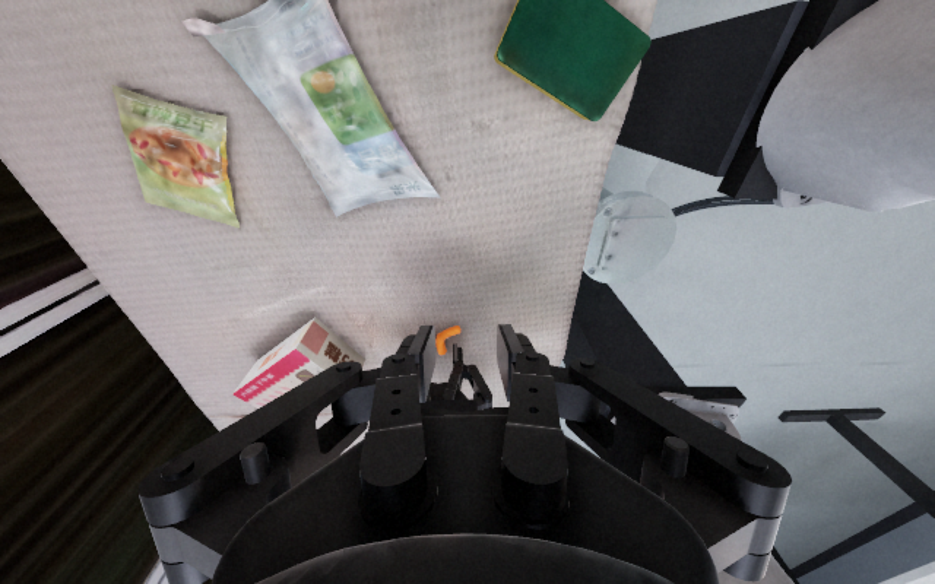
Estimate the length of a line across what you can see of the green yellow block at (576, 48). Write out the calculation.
Actual size ≈ 10.7 cm
Edge pixels: (514, 8), (626, 81)
Size in pixels = sqrt((626 - 514)^2 + (81 - 8)^2) = 134 px
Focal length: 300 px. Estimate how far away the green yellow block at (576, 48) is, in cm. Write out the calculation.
Distance = focal length * actual size / size in pixels = 300 * 10.7 / 134 = 24.0 cm
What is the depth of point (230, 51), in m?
0.25
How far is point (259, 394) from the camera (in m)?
0.41
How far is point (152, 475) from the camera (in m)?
0.06
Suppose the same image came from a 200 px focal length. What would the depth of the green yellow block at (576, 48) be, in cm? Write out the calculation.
Distance = focal length * actual size / size in pixels = 200 * 10.7 / 134 = 16.0 cm
